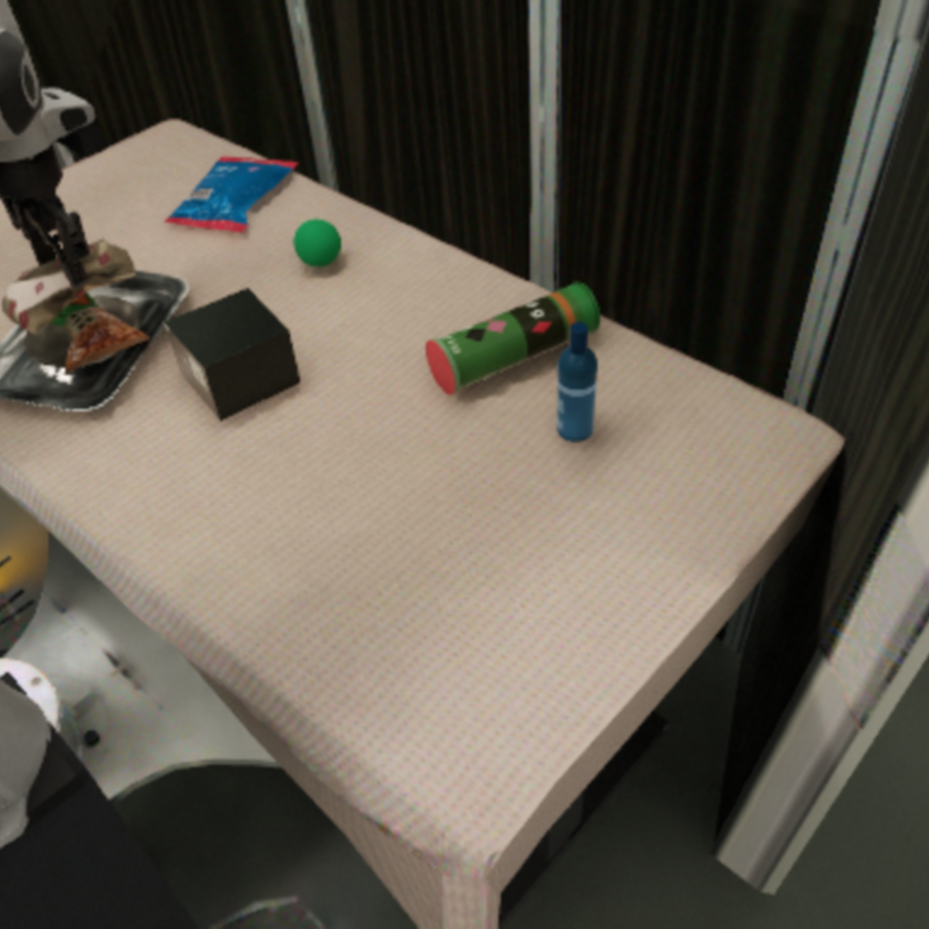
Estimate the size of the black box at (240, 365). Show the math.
True span ≈ 13.0 cm
Endpoints: (214, 302), (256, 403)
Apparent span = √((256 − 214)² + (403 − 302)²) = 109 px
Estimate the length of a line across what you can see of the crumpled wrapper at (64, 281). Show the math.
True span ≈ 15.6 cm
Endpoints: (7, 316), (120, 248)
Apparent span = √((120 − 7)² + (316 − 248)²) = 132 px
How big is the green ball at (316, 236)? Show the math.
True span ≈ 6.2 cm
Endpoints: (316, 217), (316, 265)
Apparent span = 265 − 217 = 48 px
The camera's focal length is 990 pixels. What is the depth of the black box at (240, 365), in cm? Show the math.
Depth = focal length × true span ÷ apparent span = 990 × 13.0 ÷ 109 = 118.1 cm
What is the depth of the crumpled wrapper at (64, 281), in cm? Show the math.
Depth = focal length × true span ÷ apparent span = 990 × 15.6 ÷ 132 = 117.0 cm
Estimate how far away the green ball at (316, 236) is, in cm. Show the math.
Depth = focal length × true span ÷ apparent span = 990 × 6.2 ÷ 48 = 127.9 cm
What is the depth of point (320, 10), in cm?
152.8
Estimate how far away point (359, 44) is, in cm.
151.9
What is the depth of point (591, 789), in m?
1.561
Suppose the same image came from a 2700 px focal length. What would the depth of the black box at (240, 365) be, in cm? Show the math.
Depth = focal length × true span ÷ apparent span = 2700 × 13.0 ÷ 109 = 322.0 cm
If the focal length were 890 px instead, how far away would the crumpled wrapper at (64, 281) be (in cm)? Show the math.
Depth = focal length × true span ÷ apparent span = 890 × 15.6 ÷ 132 = 105.2 cm
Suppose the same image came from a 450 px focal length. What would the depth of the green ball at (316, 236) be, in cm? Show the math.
Depth = focal length × true span ÷ apparent span = 450 × 6.2 ÷ 48 = 58.1 cm
